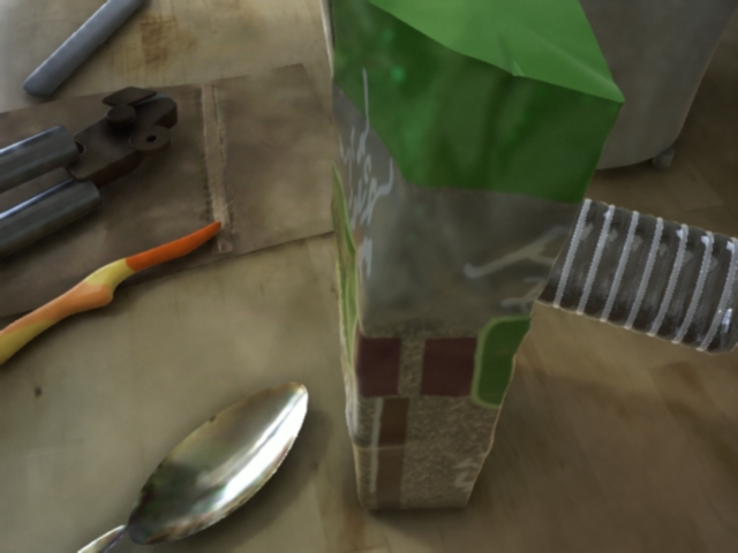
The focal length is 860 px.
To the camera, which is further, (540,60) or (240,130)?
(240,130)

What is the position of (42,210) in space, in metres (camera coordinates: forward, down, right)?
(0.439, -0.034, -0.166)

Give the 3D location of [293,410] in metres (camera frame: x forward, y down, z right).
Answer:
(0.370, 0.058, -0.032)

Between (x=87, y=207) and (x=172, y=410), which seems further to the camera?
(x=87, y=207)

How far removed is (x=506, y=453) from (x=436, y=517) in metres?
0.044

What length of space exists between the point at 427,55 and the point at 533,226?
53 millimetres

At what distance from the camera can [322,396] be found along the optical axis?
15.28 inches

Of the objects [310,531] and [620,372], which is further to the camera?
[620,372]

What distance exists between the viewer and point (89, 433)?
14.69 inches

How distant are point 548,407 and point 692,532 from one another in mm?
78

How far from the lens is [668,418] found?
0.384m

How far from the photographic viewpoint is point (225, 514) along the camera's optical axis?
1.102ft

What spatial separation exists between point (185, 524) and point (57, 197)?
0.195 m

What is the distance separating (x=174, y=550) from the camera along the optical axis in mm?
338

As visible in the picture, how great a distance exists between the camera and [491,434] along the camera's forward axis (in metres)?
0.305

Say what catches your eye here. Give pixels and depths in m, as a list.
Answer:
- metal spoon (250, 434): 0.368 m
- orange yellow wavy stick (75, 301): 0.412 m

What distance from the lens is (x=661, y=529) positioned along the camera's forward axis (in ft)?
1.141

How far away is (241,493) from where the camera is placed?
34.7cm
